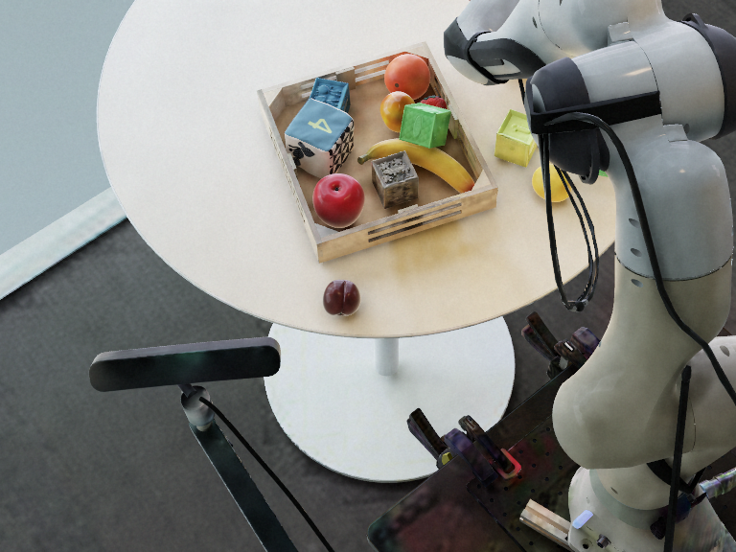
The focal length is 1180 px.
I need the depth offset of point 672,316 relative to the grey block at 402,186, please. -0.65 metres
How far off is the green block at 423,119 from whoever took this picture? 1.76 metres
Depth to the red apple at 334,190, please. 1.70 metres
